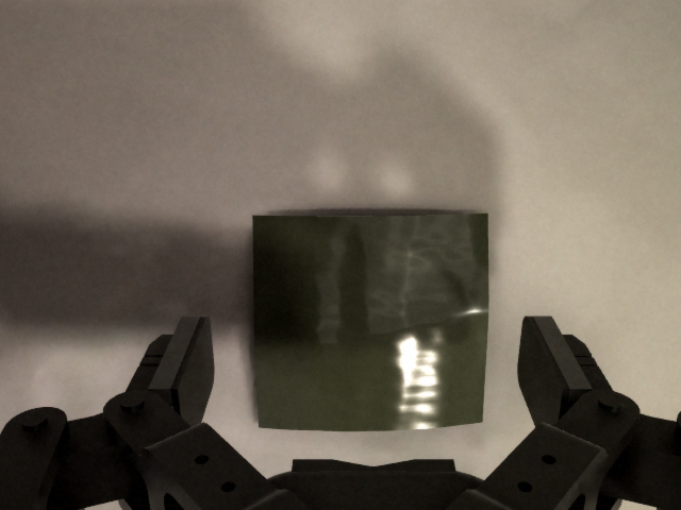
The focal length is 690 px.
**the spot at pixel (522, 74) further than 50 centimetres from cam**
No.

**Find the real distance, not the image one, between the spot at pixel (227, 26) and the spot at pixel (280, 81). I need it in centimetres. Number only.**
2.2

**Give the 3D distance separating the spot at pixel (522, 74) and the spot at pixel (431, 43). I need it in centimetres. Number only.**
2.9

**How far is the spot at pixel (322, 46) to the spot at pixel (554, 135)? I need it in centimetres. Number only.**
7.5

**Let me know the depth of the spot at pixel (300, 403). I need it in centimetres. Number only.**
21.5

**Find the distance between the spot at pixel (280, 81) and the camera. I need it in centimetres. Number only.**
20.6

